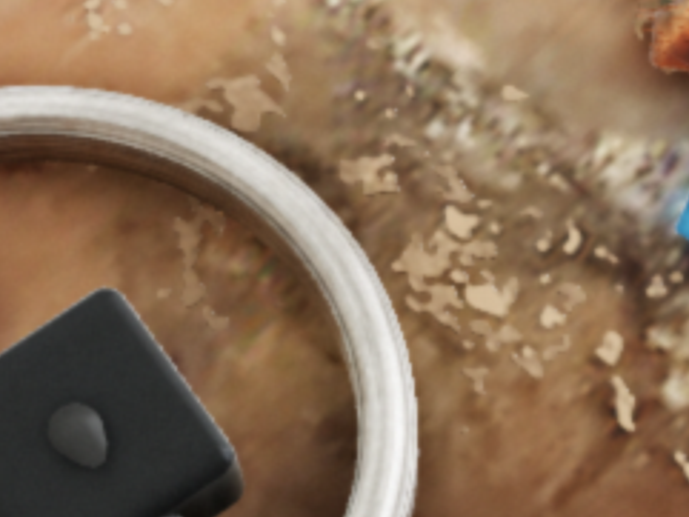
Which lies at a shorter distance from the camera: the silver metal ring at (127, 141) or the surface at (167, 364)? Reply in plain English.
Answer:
It looks like the surface at (167, 364) is nearer.
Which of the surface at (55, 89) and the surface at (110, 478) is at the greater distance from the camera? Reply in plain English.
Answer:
I think the surface at (55, 89).
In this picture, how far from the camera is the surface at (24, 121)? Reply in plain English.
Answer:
I'd say 1.4 m.
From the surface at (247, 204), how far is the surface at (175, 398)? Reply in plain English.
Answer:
Estimated: 0.3 m.
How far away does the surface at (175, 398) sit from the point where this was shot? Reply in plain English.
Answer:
Somewhere near 1.1 m.
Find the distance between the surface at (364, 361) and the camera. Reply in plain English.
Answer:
Somewhere near 1.4 m.
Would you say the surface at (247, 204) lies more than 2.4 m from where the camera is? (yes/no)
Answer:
No
